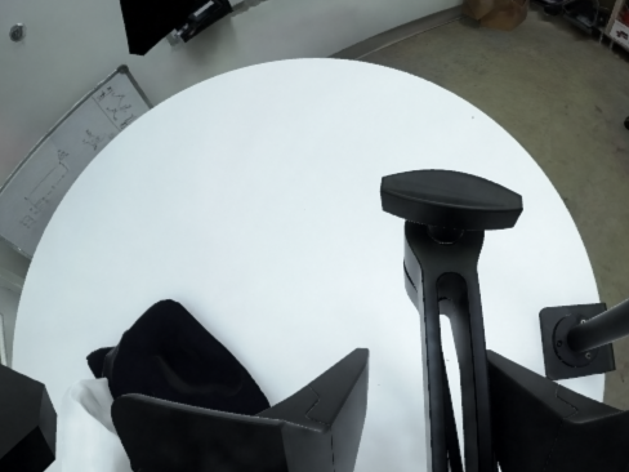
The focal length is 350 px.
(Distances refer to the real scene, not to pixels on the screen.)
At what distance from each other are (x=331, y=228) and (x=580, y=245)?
11.38 inches

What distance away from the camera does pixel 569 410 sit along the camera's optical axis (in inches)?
1.95

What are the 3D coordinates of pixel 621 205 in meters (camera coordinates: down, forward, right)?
(-0.148, 0.968, 1.173)

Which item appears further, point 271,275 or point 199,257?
point 199,257

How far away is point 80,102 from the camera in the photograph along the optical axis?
1056 millimetres

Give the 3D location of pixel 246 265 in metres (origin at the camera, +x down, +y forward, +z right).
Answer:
(0.032, 0.397, -0.078)

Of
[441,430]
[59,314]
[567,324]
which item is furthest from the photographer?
[59,314]

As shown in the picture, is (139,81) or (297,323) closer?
(297,323)

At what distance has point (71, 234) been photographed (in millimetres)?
516

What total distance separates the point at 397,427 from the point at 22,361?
61.1 centimetres

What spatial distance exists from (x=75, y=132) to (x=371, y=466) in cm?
144.8

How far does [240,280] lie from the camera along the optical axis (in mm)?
390

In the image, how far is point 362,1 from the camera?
54.56 inches

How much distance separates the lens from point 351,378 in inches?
3.11

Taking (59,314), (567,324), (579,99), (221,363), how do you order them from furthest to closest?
(579,99) → (59,314) → (221,363) → (567,324)

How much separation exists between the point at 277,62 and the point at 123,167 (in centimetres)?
32.3

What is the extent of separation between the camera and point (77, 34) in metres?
0.89

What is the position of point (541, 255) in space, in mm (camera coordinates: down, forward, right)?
(19, 318, 243)

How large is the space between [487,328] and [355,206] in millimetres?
198

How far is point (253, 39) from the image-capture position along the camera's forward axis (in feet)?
4.26

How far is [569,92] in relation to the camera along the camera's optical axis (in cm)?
128.1

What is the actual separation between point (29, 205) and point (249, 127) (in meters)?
1.29

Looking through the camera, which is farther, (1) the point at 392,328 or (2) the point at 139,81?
(2) the point at 139,81
